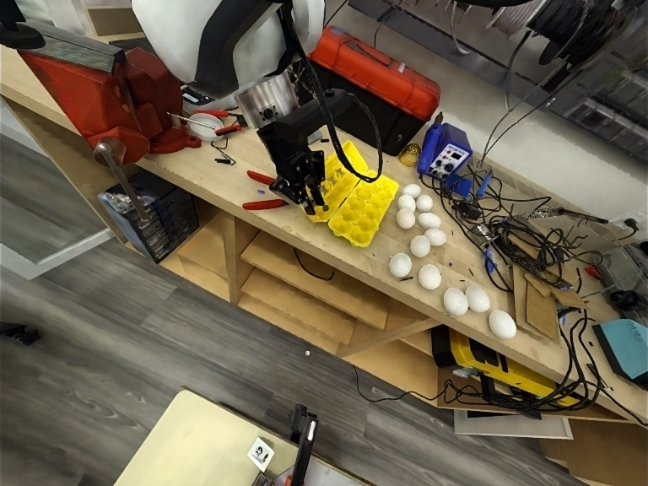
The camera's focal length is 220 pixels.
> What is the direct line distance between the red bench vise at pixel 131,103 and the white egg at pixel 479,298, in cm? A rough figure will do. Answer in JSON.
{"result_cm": 79}
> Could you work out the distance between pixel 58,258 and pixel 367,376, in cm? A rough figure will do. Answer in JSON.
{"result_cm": 163}
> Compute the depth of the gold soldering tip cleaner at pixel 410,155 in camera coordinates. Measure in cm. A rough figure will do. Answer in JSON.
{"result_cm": 77}
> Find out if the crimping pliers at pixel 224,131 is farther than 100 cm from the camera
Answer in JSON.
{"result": false}
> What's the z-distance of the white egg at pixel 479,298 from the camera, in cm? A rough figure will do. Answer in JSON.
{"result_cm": 48}
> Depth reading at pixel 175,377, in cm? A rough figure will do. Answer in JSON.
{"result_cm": 98}
